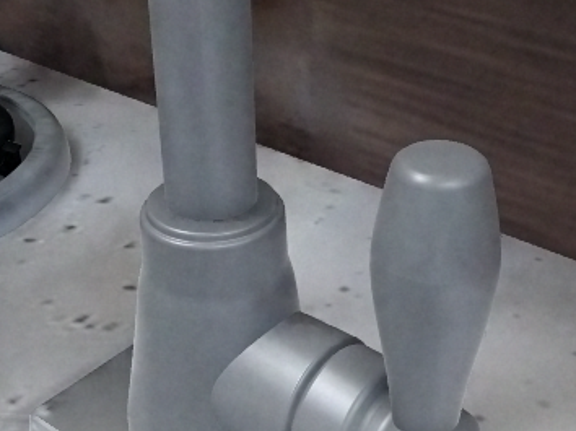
I'm checking: the tap lever at pixel 451,287 further than 38 cm from the camera? No
I'm checking: pixel 562,347 further than 40 cm from the camera? No
I'm checking: pixel 230,113 further than 9 cm from the camera? Yes
I'm checking: pixel 332,270 further than 15 cm from the camera? Yes
